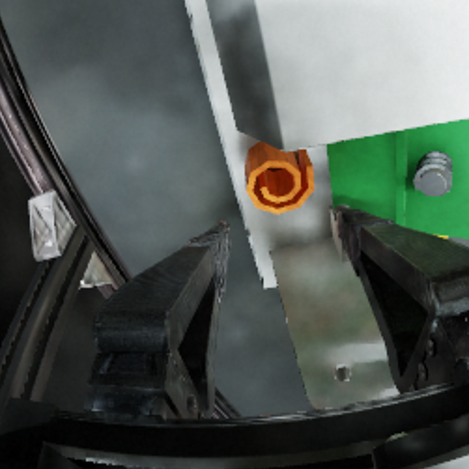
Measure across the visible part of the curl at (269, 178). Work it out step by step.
Actual size ≈ 3.3 cm
Edge pixels: (244, 178), (313, 178)
Apparent size = 313 − 244 = 69 px
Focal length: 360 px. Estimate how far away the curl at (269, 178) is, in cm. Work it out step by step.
Distance = focal length × actual size ÷ apparent size = 360 × 3.3 ÷ 69 = 17.2 cm
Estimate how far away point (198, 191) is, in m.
0.217
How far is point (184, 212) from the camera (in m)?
0.224
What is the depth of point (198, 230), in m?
0.233
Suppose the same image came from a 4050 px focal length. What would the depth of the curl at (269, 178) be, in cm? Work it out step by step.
Distance = focal length × actual size ÷ apparent size = 4050 × 3.3 ÷ 69 = 193.7 cm
